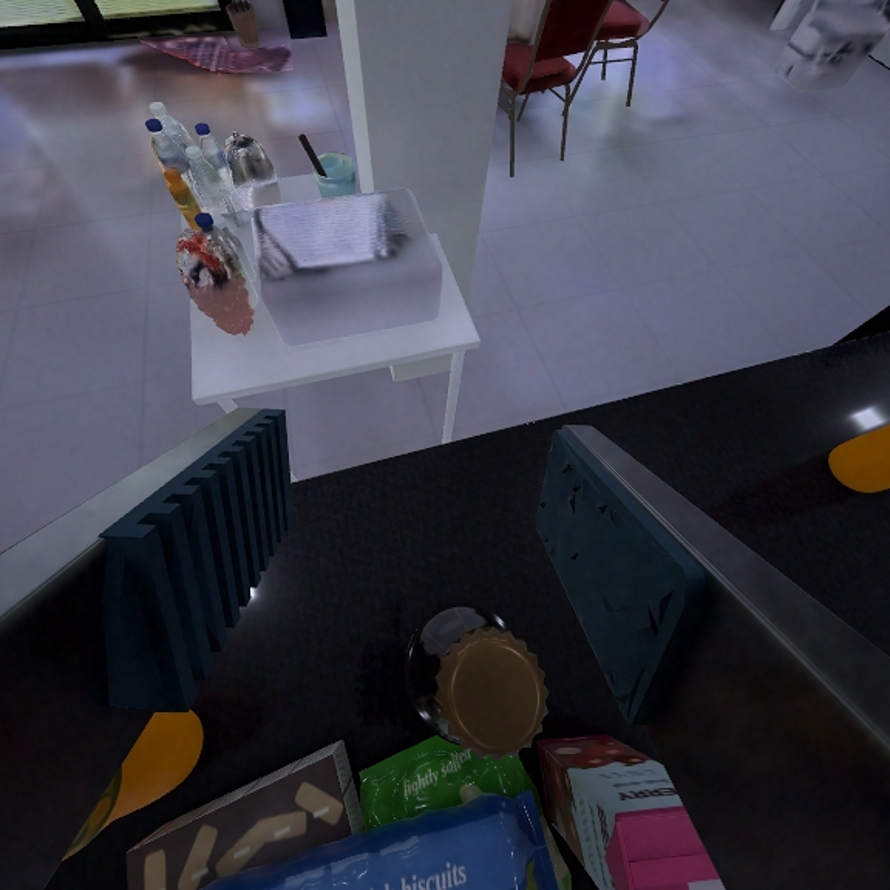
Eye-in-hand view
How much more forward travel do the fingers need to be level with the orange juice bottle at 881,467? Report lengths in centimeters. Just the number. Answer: 19.8
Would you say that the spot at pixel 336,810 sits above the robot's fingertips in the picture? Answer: no
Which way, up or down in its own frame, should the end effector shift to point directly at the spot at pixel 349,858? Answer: down
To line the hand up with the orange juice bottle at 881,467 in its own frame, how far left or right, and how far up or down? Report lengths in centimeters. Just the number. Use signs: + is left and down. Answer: (-35.5, 9.5)
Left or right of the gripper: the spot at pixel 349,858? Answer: left
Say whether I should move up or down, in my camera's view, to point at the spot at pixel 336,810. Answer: down
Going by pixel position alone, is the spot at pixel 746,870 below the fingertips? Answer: yes
